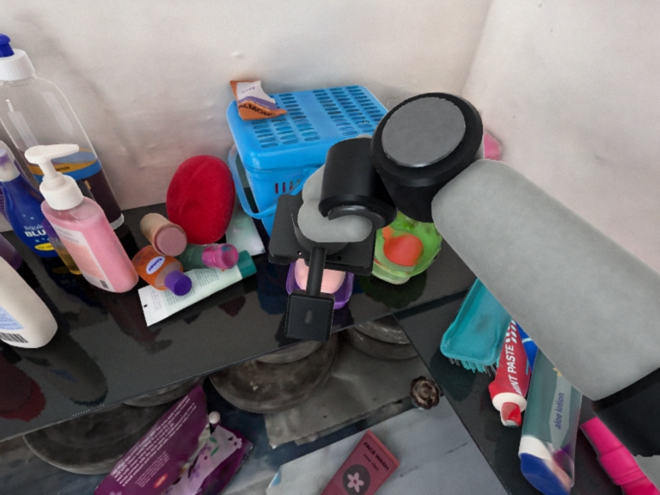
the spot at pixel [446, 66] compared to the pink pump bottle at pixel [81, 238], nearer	The pink pump bottle at pixel [81, 238].
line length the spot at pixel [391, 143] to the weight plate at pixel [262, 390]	522 mm.
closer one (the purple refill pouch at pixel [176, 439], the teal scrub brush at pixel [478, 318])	The teal scrub brush.
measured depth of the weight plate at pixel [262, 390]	617 mm.
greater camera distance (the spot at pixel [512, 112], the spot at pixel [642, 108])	The spot at pixel [512, 112].
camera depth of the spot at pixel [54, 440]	543 mm.
